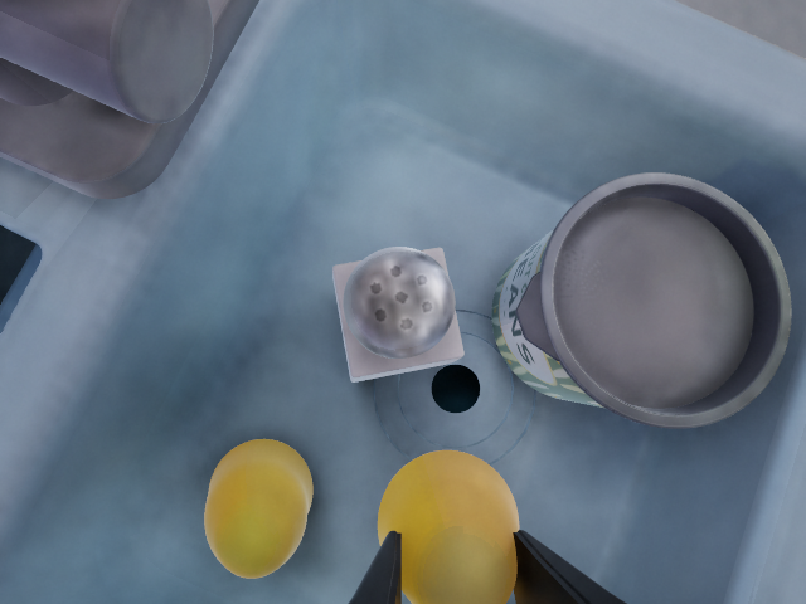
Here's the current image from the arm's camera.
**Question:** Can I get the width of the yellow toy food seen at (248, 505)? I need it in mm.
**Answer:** 30 millimetres

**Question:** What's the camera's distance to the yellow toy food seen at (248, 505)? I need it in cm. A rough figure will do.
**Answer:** 12 centimetres

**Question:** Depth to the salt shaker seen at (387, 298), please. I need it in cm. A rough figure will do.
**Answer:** 9 centimetres

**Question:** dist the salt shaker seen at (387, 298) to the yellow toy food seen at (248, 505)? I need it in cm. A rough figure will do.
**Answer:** 7 centimetres

